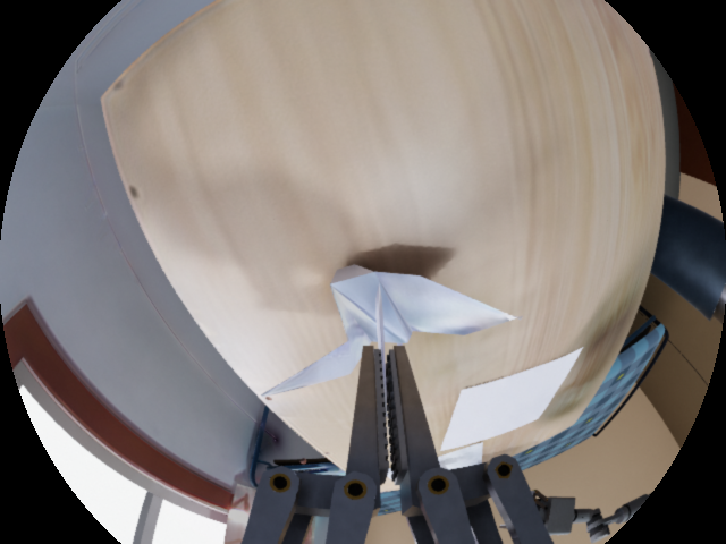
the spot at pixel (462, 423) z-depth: 30.2 cm
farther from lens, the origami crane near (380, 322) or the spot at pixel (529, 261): the spot at pixel (529, 261)
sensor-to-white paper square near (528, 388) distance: 27.9 cm
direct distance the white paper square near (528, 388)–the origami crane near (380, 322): 30.9 cm
